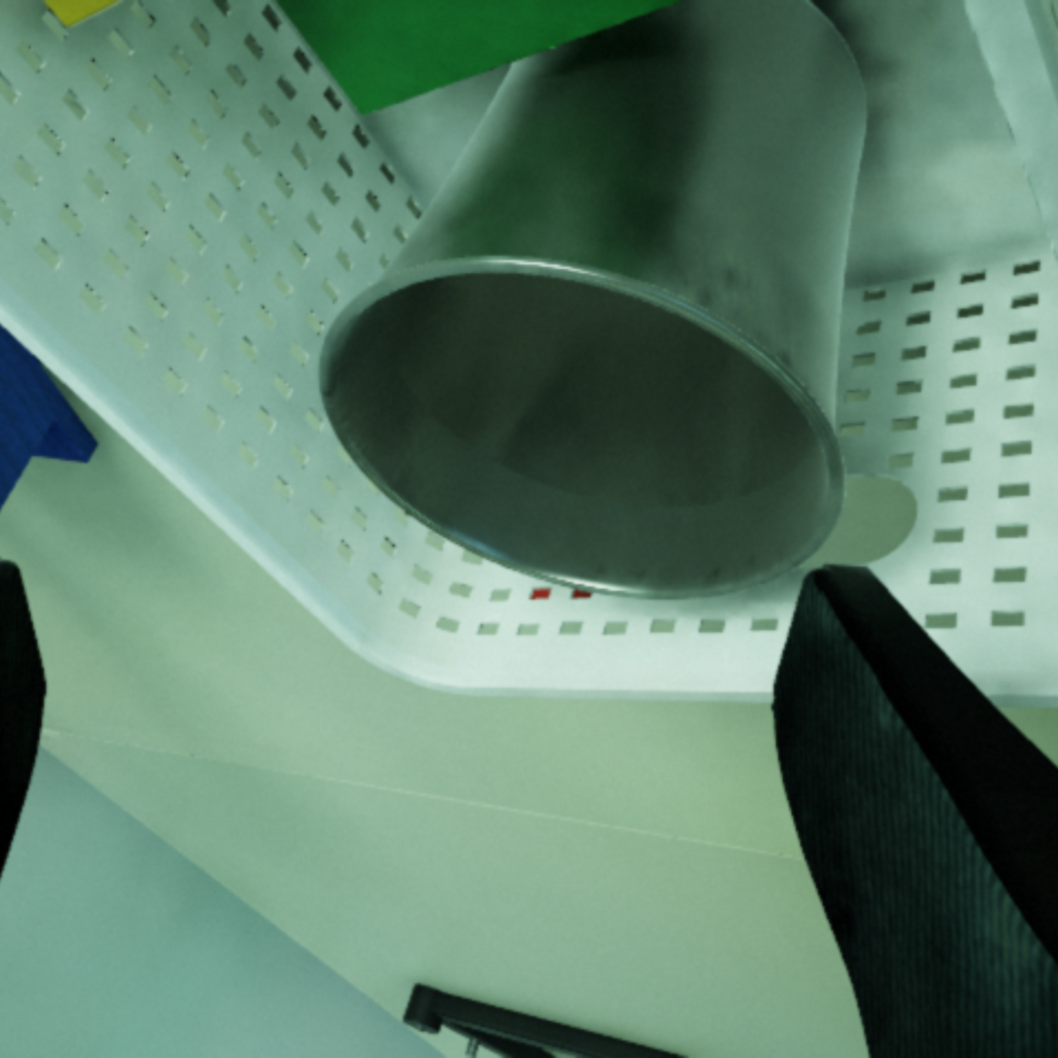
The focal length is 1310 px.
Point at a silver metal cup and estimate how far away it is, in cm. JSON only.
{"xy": [613, 349], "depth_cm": 23.9}
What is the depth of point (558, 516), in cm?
22.6
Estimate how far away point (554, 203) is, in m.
0.170
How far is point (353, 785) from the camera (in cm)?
62.1
